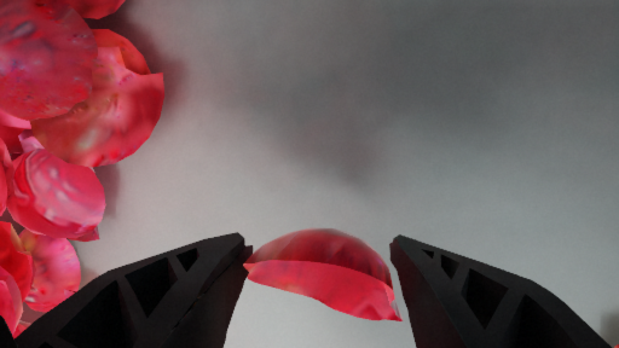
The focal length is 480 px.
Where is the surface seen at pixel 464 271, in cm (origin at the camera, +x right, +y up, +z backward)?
(3.2, -2.0, -9.9)

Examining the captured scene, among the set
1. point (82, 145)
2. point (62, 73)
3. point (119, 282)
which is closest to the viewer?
point (119, 282)

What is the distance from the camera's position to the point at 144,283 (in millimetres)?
99

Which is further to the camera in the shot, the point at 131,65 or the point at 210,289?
the point at 131,65

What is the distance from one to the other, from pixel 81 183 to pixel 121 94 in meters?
0.040

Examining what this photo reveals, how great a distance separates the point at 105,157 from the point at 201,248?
81mm

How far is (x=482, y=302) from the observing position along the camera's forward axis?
97mm

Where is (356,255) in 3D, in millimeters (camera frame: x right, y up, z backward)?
(9, -16, -95)

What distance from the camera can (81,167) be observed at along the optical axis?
0.616 feet

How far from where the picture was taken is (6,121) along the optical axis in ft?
0.597

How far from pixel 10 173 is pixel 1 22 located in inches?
2.10

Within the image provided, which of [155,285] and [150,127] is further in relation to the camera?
[150,127]

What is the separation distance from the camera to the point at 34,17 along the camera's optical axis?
14.8 cm

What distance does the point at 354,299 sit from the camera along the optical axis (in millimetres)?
134

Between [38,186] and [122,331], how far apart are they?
11.4 centimetres

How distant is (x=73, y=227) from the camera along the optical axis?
19.0 cm

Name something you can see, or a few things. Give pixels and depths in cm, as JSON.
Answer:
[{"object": "pink shell", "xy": [302, 262], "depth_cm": 13.0}]

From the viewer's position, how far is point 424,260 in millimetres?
106
